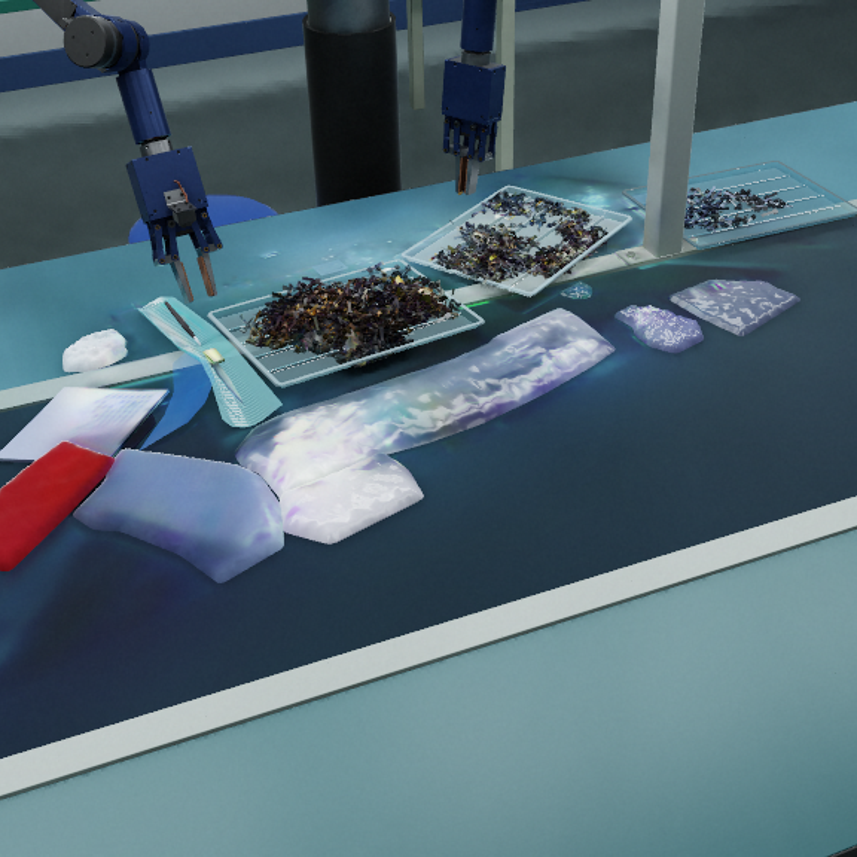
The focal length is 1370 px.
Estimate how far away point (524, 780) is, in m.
1.25
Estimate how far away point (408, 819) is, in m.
1.22
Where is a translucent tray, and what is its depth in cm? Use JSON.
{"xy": [436, 238], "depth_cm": 212.9}
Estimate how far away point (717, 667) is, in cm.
136.4
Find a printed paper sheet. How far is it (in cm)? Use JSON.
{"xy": [76, 417], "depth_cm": 173.5}
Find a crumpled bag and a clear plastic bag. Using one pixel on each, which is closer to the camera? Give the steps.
Crumpled bag: at (659, 331), depth ~ 187.0 cm
Clear plastic bag: at (351, 435), depth ~ 167.9 cm
Compare the depths: 167.9 < 187.0
Closer to the camera: clear plastic bag
